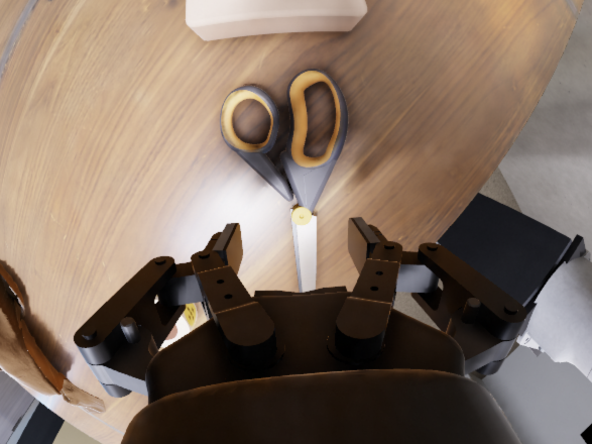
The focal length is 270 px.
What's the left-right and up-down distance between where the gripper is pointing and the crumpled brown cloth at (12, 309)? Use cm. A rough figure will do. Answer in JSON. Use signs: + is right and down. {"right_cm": -40, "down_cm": 16}
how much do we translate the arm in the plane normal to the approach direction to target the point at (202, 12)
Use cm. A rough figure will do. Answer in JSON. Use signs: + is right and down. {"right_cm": -6, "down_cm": -13}
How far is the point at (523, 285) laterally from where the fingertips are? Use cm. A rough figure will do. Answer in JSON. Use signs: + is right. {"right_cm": 34}
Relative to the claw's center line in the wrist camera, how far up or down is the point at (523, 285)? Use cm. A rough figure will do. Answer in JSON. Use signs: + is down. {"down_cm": 15}
